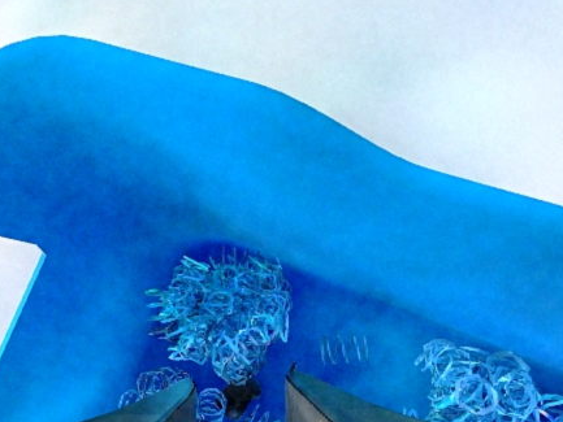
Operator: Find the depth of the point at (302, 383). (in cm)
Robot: 7.0 cm
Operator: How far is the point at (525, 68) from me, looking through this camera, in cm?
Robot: 10.9 cm
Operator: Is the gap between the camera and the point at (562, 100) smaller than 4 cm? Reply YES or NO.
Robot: NO
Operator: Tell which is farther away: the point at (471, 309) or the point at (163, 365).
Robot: the point at (163, 365)
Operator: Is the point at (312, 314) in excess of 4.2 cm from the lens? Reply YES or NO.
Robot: YES
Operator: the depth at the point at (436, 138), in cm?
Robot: 10.9 cm
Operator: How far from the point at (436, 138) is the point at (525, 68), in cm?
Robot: 2.7 cm
